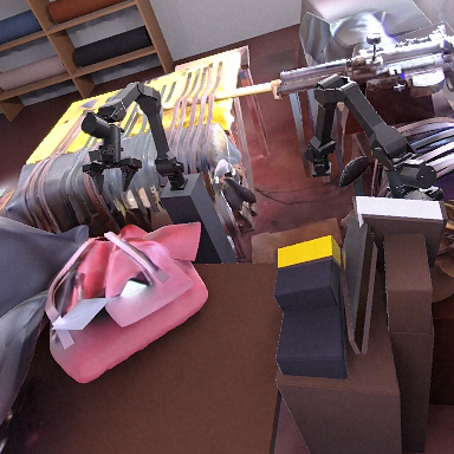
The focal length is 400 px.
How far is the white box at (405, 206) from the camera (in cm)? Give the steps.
Actual size ≈ 17.8 cm
Endpoints: (357, 211), (439, 204)
Size in the image = √((439 − 357)² + (211 − 204)²) = 82 px
Depth = focal length × actual size / size in the image = 400 × 17.8 / 82 = 86.8 cm
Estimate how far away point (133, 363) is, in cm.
117.7
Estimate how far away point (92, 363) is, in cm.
110.4
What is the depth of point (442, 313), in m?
1.134
